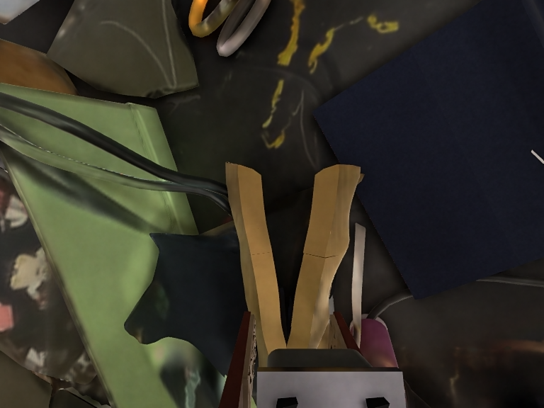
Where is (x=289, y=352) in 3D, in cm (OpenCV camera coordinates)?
(0.4, 3.6, 6.1)

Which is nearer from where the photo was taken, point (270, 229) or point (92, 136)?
point (92, 136)

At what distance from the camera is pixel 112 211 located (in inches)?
5.88

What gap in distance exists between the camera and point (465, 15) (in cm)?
14.2

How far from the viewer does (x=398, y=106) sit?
6.25 inches

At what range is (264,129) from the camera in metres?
0.193

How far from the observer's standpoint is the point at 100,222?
14.1cm

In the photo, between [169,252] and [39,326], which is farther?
[169,252]

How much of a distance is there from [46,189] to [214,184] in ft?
0.256

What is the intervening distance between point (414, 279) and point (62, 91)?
0.311 metres

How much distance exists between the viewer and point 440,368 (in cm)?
20.1

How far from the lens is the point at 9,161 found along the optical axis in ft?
0.355

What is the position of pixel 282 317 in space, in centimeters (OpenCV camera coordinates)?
(0.9, 8.9, 19.7)

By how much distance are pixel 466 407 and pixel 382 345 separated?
0.107m

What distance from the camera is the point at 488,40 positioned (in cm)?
14.1

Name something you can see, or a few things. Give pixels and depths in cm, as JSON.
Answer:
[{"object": "olive fabric scrap", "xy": [100, 57], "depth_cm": 19.8}, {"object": "thin off-white strip", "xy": [355, 300], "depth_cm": 16.3}, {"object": "scissors", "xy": [228, 39], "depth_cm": 17.8}, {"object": "black cable", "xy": [195, 188], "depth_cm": 12.9}]

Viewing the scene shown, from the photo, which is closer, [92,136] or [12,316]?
[92,136]

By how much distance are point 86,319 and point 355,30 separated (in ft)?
0.750
